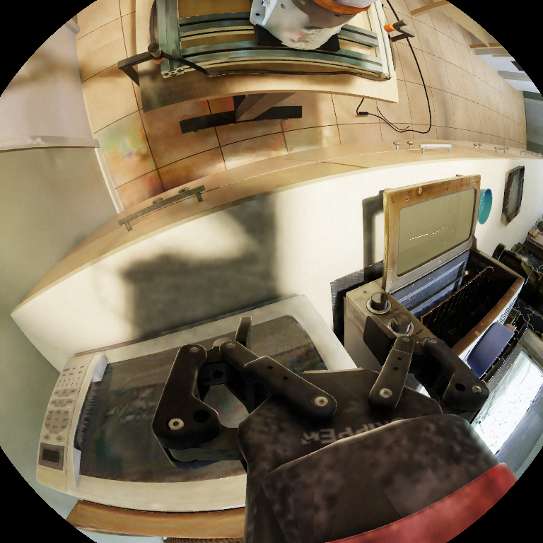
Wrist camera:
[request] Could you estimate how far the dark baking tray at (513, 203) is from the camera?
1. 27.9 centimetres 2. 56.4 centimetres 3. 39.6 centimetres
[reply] 2. 56.4 centimetres
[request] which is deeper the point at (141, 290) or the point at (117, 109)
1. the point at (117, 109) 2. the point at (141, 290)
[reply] 1. the point at (117, 109)
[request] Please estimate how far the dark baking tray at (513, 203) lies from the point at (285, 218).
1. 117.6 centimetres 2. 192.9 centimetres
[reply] 1. 117.6 centimetres
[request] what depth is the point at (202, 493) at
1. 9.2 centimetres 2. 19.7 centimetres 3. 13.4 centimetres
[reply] 3. 13.4 centimetres
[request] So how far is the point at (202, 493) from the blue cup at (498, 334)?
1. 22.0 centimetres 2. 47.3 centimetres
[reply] 2. 47.3 centimetres
